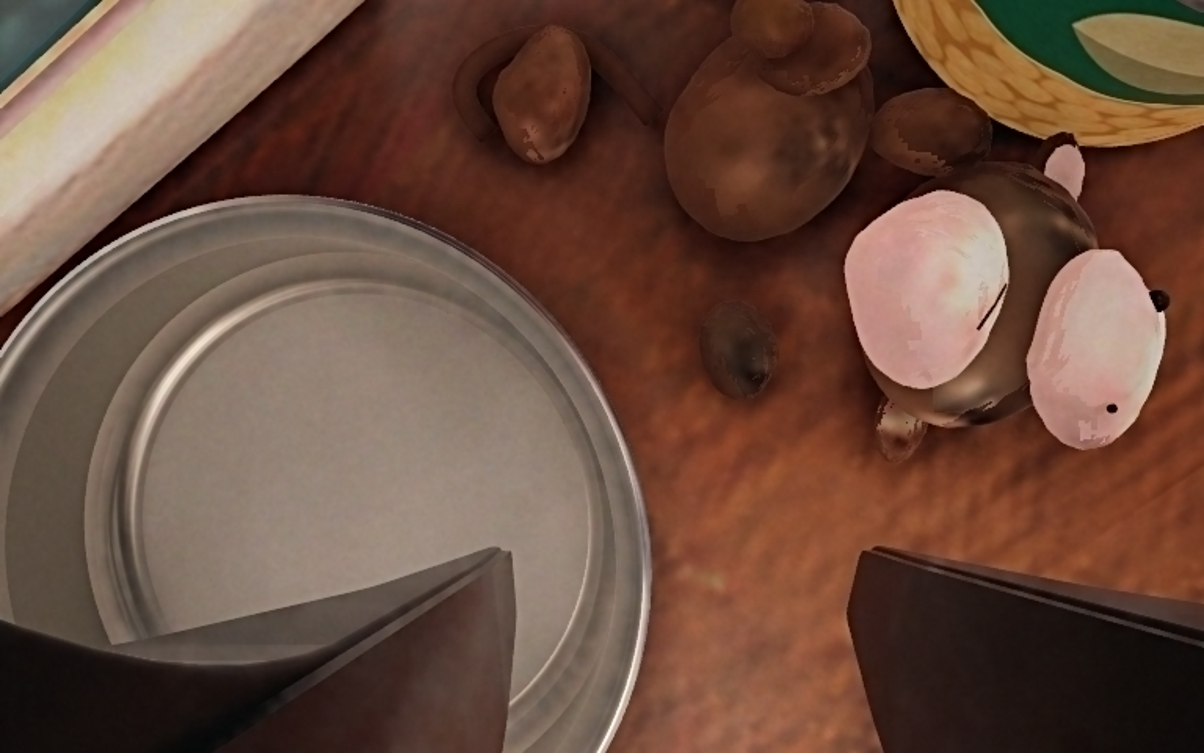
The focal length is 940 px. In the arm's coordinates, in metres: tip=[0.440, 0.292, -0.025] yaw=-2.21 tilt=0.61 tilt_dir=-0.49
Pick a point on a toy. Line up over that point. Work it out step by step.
Toy: at (1005, 311)
Where the gripper would land: (687, 517)
Offset right in the image ≈ 0.039 m
Offset up in the image ≈ 0.031 m
Image right, in the arm's axes = (cos(yaw), sin(yaw)) = (cos(-2.21), sin(-2.21)) = (-0.597, -0.803)
Image up, in the arm's axes = (-sin(yaw), cos(yaw)) = (0.803, -0.597)
Move = offset right × image right + offset up × image up = 0.039 × (-0.597, -0.803) + 0.031 × (0.803, -0.597) = (0.002, -0.050) m
Target = tip + move = (0.440, 0.292) + (0.002, -0.050) = (0.442, 0.242) m
Length of the move = √(0.002² + (-0.050)²) = 0.050 m
Already lined up (within 0.02 m)? 0.050 ≥ 0.02, so no
